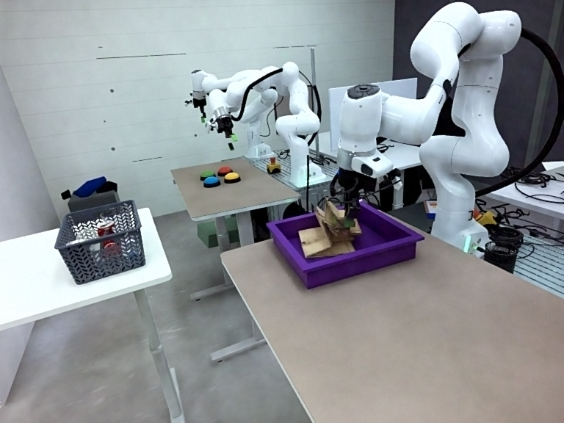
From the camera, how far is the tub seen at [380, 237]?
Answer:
about 1040 millimeters
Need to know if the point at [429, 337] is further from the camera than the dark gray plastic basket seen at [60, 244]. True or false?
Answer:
false
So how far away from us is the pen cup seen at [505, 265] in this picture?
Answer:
about 974 millimeters
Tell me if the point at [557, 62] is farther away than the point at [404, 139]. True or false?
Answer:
true
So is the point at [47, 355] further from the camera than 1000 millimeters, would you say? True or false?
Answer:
true
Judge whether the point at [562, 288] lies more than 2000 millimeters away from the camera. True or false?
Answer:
false
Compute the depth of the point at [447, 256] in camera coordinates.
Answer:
about 916 millimeters
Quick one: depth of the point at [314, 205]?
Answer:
about 2041 millimeters
